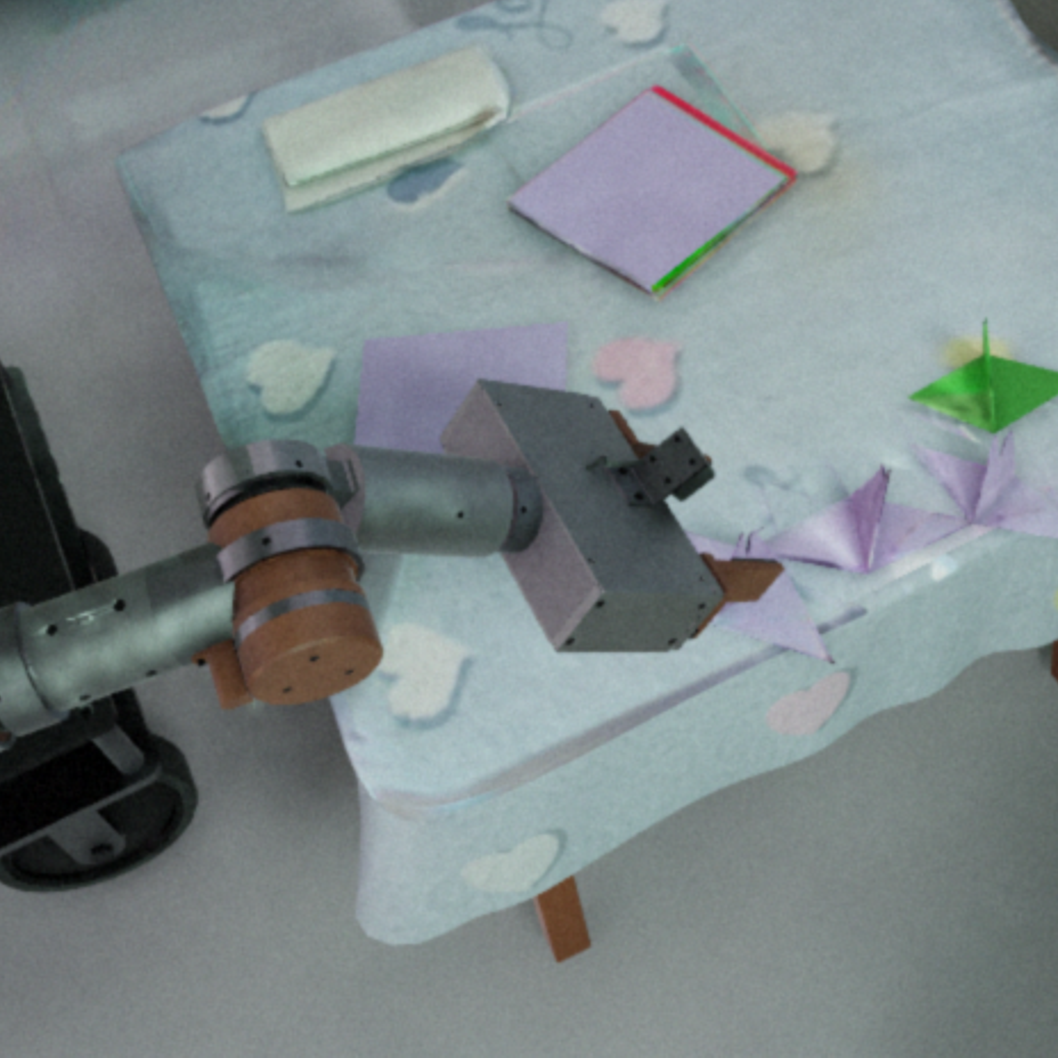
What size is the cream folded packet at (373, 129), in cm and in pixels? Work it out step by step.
Real size ~ 19.4 cm
Endpoints: (280, 165), (505, 79)
Size in the image = sqrt((505 - 280)**2 + (165 - 79)**2) = 241 px
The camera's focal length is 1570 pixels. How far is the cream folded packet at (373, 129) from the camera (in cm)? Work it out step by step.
Distance from the camera = focal length * real size / size in the image = 1570 * 19.4 / 241 = 126.4 cm
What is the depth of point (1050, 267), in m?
1.112
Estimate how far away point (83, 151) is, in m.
2.046
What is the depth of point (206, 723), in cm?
155.6
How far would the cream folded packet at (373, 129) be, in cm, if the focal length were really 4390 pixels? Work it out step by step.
Distance from the camera = focal length * real size / size in the image = 4390 * 19.4 / 241 = 353.4 cm
